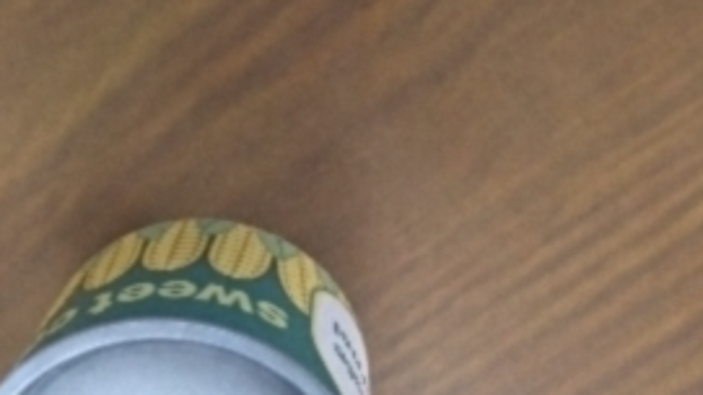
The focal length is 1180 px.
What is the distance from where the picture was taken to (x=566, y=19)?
0.24 meters

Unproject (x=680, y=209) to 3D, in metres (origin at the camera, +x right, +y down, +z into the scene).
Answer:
(0.071, 0.003, 0.257)

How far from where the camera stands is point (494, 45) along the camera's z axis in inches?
9.69

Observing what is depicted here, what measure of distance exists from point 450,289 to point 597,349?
3.7 centimetres

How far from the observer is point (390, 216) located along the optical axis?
256 mm

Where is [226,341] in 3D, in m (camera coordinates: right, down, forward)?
(-0.018, 0.021, 0.172)

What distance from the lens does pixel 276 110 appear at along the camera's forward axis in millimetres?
249

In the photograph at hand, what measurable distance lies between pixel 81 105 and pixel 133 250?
0.163 feet

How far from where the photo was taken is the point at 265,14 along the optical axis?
0.798 feet

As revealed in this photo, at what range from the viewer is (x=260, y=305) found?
18.8cm

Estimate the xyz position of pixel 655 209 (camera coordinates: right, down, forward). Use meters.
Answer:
(0.065, 0.003, 0.256)

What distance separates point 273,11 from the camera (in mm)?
243

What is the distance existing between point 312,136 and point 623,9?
6.9 cm

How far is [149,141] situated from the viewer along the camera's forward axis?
25.0 cm

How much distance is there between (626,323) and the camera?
0.865ft
